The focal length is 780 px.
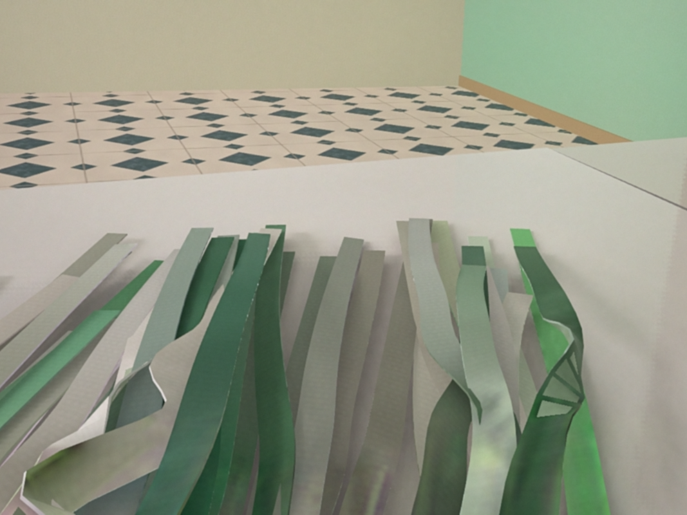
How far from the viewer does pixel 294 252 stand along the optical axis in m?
0.332

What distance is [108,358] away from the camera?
0.208 m

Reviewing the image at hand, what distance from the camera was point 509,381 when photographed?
0.690ft

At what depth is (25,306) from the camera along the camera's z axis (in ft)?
0.886

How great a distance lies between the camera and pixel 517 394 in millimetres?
204

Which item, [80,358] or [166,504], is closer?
[166,504]

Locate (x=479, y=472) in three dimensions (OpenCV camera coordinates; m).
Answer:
(0.027, 0.043, 0.155)

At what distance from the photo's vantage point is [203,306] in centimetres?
23.4

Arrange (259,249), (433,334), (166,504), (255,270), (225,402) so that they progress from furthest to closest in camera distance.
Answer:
(259,249) > (255,270) > (433,334) > (225,402) > (166,504)

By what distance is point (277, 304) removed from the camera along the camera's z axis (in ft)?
0.847

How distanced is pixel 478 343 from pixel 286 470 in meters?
0.068

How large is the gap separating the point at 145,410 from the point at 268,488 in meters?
0.032

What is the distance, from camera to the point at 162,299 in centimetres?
24.2

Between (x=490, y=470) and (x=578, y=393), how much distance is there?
3.6 centimetres

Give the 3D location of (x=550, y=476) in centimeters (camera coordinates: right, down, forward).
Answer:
(3.8, 4.0, 14.3)

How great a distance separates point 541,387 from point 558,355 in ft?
0.251

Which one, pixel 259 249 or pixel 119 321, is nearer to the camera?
pixel 119 321
